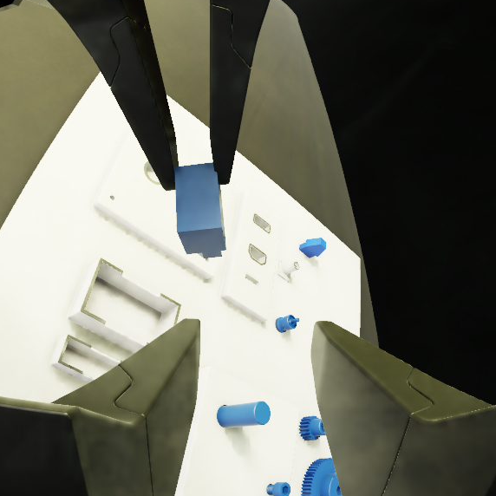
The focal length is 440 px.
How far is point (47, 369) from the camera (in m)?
0.24
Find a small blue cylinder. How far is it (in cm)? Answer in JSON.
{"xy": [240, 416], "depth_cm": 27.3}
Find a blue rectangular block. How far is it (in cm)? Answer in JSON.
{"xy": [198, 238], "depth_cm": 12.0}
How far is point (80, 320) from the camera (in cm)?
25.7
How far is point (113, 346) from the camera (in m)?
0.27
